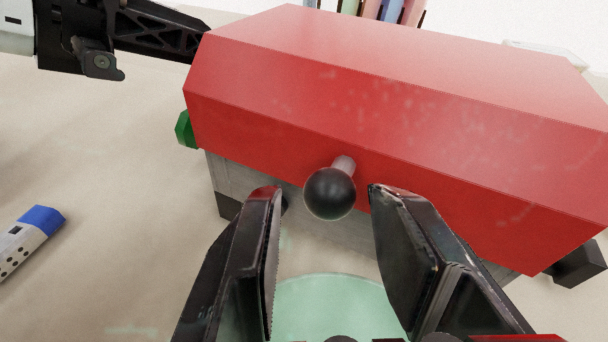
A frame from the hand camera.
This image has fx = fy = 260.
Between point (405, 204) and the perforated grey tube located at (30, 230), how far is it?
Answer:
0.25 metres
How far is the perforated grey tube located at (30, 230) from me, looking through this camera?
Answer:
0.18 metres
Which is closer to the camera if you compare point (54, 282) and point (405, 204)?
Answer:
point (405, 204)
